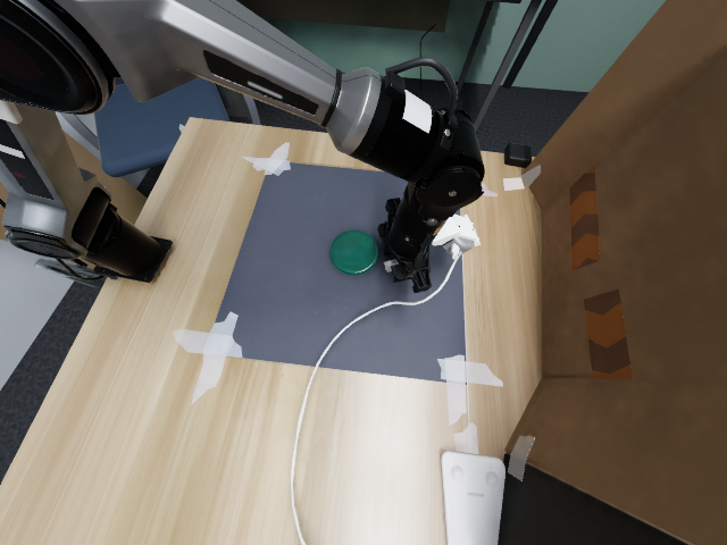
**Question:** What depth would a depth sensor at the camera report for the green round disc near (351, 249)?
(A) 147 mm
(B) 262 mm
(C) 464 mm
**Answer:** C

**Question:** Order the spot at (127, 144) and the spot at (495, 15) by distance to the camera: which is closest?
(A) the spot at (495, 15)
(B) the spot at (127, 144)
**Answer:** B

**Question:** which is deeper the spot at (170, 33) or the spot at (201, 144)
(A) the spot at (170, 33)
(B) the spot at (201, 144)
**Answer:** B

